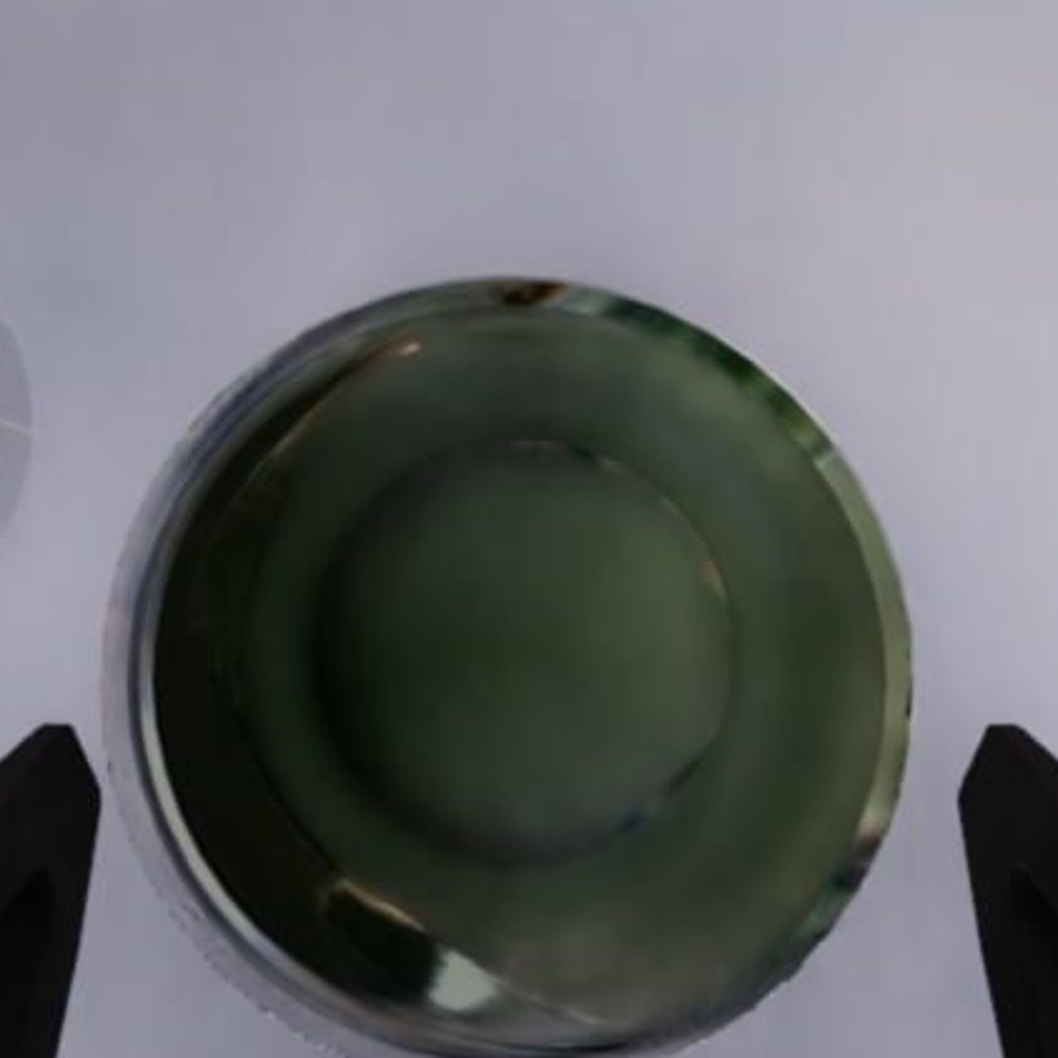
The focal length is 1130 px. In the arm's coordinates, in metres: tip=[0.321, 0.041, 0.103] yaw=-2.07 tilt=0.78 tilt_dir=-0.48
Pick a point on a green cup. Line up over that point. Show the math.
Green cup: pixel (462, 668)
Where the gripper would land: (534, 711)
Error right in the picture ≈ -0.012 m
Error up in the picture ≈ 0.007 m
Picture right, in the arm's axes = (cos(yaw), sin(yaw)) = (cos(-2.07), sin(-2.07)) = (-0.479, -0.878)
Picture up, in the arm's axes = (-sin(yaw), cos(yaw)) = (0.878, -0.479)
Move = error right × picture right + error up × picture up = -0.012 × (-0.479, -0.878) + 0.007 × (0.878, -0.479) = (0.012, 0.007) m
Target = tip + move = (0.321, 0.041) + (0.012, 0.007) = (0.333, 0.048) m
Length of the move = √(0.012² + 0.007²) = 0.014 m
Already lined up (within 0.02 m)? 0.014 < 0.02, so yes
